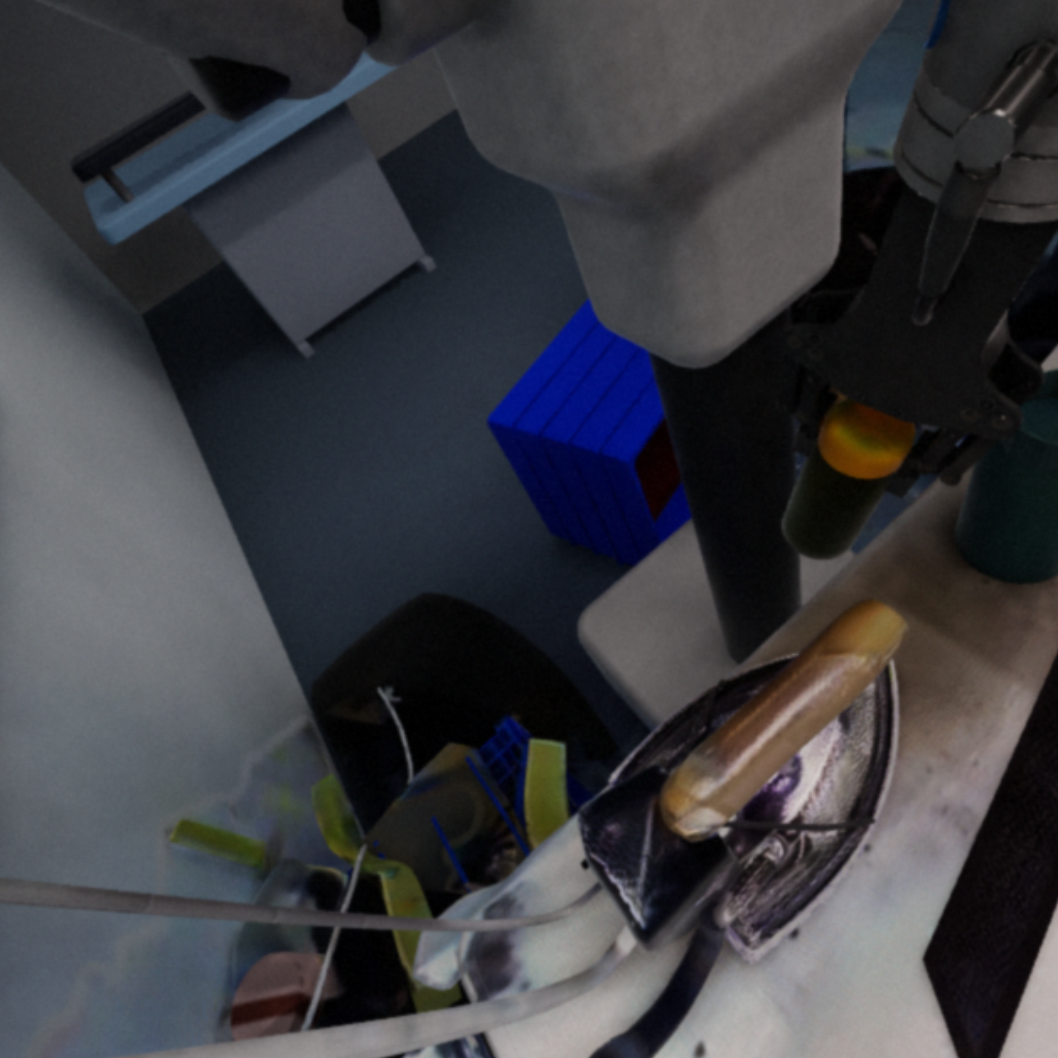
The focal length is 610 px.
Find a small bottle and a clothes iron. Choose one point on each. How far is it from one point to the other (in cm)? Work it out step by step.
Small bottle: at (851, 448), depth ≈ 26.5 cm
Clothes iron: at (666, 831), depth ≈ 33.1 cm
Difference across the image ≈ 21.2 cm
Depth difference = 33.1 − 26.5 = 6.6 cm
Total distance = √(difference across the image² + depth difference²) = √(21.2² + 6.6²) = 22.2 cm
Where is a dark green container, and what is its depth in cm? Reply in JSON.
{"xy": [1050, 482], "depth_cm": 37.7}
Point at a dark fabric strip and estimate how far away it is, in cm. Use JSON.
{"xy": [1043, 762], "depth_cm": 38.8}
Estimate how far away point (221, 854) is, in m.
0.85
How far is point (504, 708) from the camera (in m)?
1.28
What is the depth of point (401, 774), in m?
1.30
